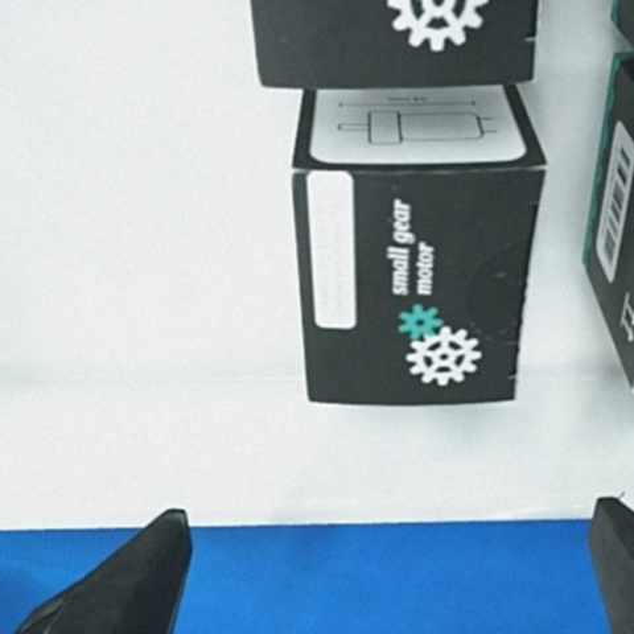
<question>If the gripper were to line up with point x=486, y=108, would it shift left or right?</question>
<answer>right</answer>
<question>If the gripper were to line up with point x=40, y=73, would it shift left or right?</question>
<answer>left</answer>
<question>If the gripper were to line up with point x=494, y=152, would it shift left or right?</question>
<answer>right</answer>
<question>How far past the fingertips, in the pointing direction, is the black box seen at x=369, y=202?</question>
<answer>roughly 49 millimetres</answer>
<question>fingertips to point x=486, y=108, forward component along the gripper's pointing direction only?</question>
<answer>roughly 77 millimetres</answer>
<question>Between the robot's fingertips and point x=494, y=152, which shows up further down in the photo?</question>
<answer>the robot's fingertips</answer>
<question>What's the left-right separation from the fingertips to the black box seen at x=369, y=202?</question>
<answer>4 millimetres to the left</answer>
